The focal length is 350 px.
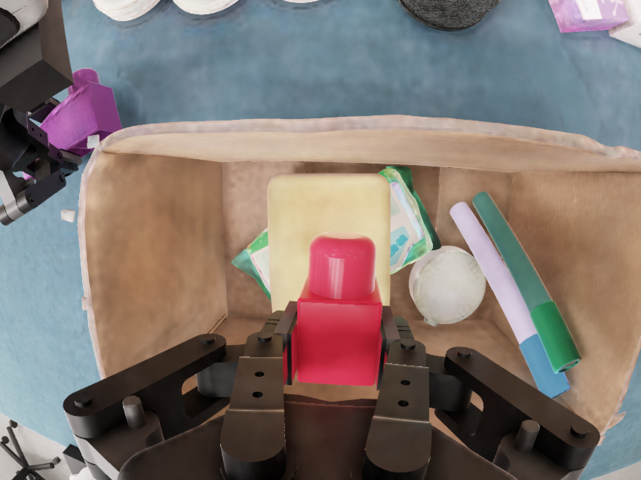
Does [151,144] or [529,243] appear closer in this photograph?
[151,144]

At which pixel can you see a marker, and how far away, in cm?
(473, 233), 21.7 cm

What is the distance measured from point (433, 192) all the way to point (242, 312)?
0.174 metres

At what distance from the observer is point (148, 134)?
0.100 m

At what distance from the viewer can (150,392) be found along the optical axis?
80mm

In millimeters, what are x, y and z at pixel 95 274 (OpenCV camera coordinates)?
(-89, 14, 118)

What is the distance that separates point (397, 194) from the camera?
8.60 inches

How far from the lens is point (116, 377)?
3.18 inches

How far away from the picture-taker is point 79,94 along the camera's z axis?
19.5 centimetres

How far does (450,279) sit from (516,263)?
0.056 meters

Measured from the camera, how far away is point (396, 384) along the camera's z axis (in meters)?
0.080

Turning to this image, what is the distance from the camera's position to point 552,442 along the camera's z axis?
60 mm

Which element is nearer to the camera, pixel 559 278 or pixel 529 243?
pixel 559 278

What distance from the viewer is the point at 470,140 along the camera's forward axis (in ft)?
0.356

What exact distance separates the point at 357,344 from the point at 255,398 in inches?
2.49

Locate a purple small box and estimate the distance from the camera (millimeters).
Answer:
[593,1], 172 millimeters

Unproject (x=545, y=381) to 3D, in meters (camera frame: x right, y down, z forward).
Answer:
(0.120, 0.077, 0.150)

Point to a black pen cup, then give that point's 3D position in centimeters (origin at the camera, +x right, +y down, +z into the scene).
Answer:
[452, 11], at (8.7, -15.1, 18.6)

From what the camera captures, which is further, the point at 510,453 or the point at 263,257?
the point at 263,257

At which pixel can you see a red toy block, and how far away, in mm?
[329,354], 130 mm

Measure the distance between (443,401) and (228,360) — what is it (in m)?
0.072
